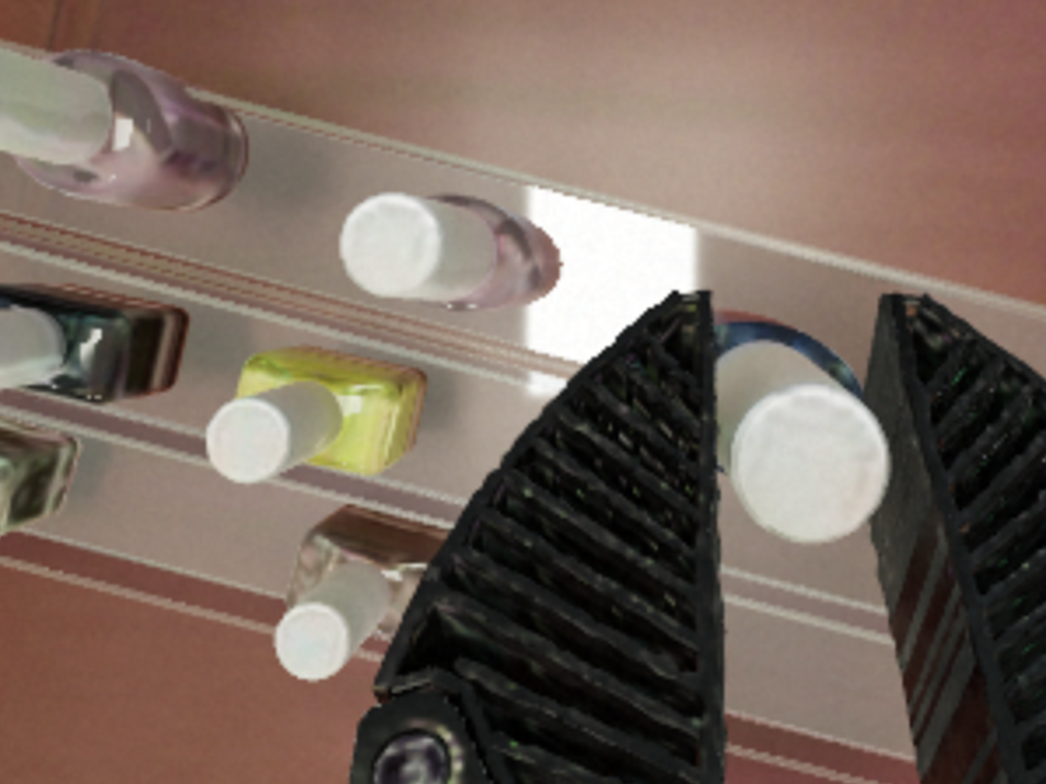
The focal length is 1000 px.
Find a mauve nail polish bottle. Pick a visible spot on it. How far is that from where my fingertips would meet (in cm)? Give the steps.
Where the fingertips would meet: pixel (784, 367), depth ≈ 11.2 cm
Mauve nail polish bottle: pixel (208, 138), depth ≈ 20.6 cm
Ahead = object depth - fingertip depth = 20.6 - 11.2 = 9.4 cm
Right of the fingertips ≈ -10.7 cm
Down from the fingertips ≈ -3.6 cm
Straight-line distance = sqrt(ahead^2 + right^2 + down^2) = sqrt(9.4^2 + (-10.7)^2 + (-3.6)^2) = 14.7 cm
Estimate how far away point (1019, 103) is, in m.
0.287
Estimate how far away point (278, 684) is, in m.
0.281
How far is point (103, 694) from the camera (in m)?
0.281
